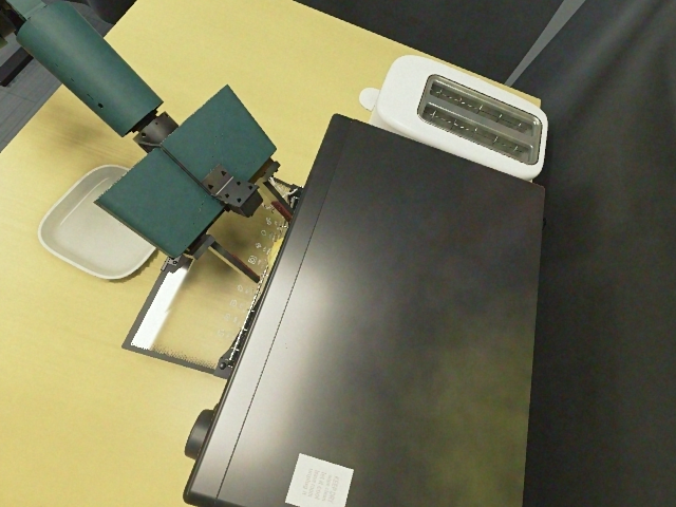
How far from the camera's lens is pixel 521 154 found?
43.3 centimetres

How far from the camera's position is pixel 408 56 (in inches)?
16.81

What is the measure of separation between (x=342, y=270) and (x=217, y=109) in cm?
18.5

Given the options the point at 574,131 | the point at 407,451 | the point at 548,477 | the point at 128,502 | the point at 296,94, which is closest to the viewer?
the point at 407,451

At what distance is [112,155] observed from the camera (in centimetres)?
48.5

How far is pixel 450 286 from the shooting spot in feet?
0.94

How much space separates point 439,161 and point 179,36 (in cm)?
54.4

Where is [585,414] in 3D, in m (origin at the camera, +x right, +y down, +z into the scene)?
(0.333, 0.217, 0.439)

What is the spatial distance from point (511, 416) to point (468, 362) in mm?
51

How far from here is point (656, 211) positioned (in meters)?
0.43

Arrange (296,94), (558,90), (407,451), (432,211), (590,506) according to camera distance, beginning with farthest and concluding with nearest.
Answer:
(558,90) → (296,94) → (590,506) → (432,211) → (407,451)

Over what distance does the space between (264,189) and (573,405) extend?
1.684 ft

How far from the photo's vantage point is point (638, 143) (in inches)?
18.99

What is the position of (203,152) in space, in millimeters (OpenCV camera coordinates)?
(-120, -90, 291)

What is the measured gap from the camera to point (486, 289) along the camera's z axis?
0.29 meters

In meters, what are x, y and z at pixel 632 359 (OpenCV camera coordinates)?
(0.360, 0.130, 0.400)

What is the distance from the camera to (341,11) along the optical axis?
877mm

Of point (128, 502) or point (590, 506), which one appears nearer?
point (128, 502)

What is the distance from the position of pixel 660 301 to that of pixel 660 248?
6.9cm

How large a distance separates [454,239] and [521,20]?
765mm

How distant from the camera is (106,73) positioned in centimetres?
24.2

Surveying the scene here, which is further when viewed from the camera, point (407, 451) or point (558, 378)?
point (558, 378)

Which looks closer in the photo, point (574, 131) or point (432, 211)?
point (432, 211)
